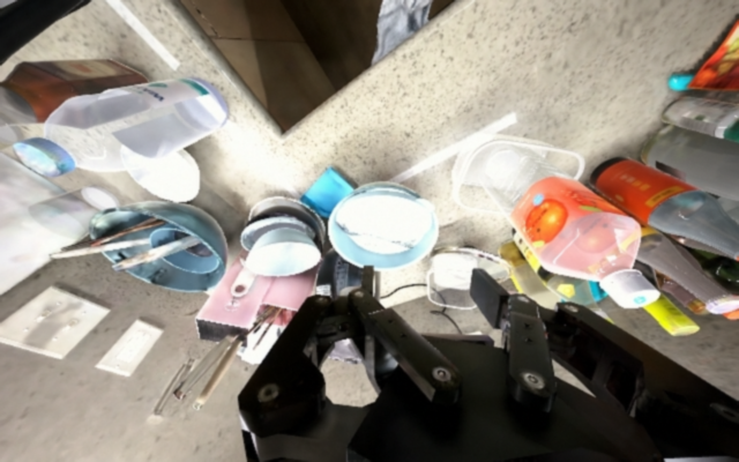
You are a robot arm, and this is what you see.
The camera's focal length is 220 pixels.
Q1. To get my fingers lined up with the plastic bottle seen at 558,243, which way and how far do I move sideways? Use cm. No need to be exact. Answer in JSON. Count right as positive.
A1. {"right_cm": 17}

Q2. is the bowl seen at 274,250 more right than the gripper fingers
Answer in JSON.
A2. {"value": false}

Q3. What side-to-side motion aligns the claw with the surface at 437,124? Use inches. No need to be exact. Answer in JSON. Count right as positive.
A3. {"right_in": 3}

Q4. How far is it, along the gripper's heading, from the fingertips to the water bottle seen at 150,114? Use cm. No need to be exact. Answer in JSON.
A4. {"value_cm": 13}

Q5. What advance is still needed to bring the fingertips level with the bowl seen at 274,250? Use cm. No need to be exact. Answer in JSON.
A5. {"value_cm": 34}

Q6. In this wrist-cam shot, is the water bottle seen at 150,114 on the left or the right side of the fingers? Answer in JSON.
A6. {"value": "left"}

